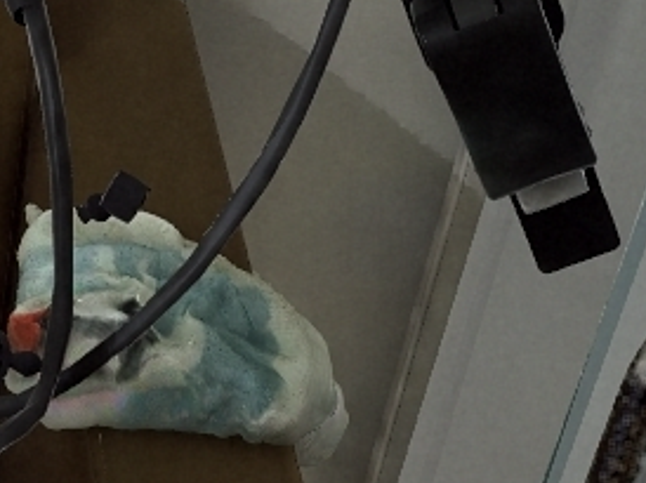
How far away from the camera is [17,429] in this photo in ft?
1.79

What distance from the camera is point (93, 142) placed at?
59.70 inches

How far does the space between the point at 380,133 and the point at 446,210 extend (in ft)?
0.27

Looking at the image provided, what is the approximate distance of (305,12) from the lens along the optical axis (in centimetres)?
177.2

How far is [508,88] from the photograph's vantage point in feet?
1.93

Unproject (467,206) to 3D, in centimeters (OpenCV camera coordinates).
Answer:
(10.4, -2.5, 188.4)

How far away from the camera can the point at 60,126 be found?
1.689ft

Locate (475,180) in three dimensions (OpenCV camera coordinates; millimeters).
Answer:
(108, -43, 1870)

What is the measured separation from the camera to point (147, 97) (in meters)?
1.56

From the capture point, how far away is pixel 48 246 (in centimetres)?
138.7

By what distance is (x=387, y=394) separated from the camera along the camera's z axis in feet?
6.58

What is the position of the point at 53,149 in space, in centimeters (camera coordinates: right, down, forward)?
(-5.3, -1.8, 51.5)

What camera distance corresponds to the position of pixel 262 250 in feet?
6.22
